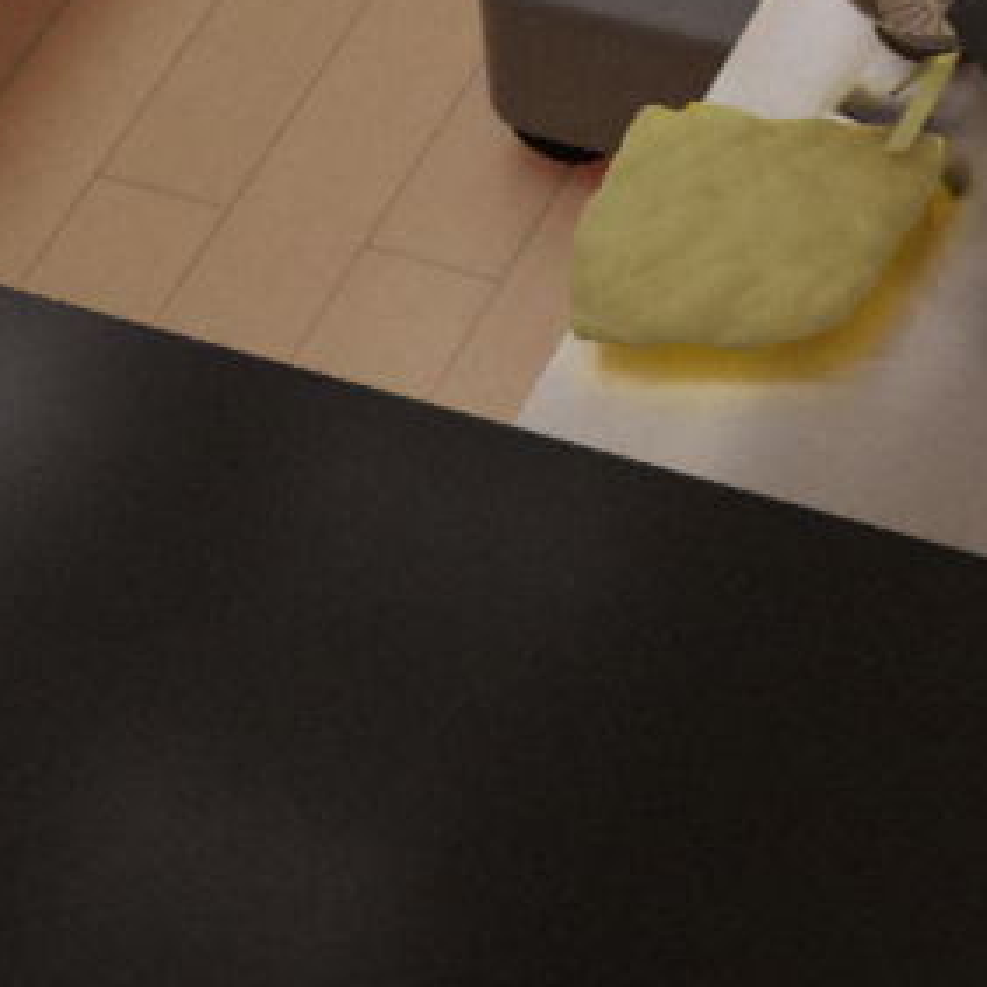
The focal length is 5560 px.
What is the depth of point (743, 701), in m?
3.96
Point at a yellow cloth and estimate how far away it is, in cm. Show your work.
Position in the image: (799, 218)
Endpoints: (570, 250), (934, 186)
Size in the image = sqrt((934 - 570)^2 + (250 - 186)^2) = 370 px
True size ≈ 29.7 cm
Depth = focal length * true size / size in the image = 5560 * 29.7 / 370 = 446.3 cm
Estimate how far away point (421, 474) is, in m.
4.13
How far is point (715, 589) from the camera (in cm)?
404.0
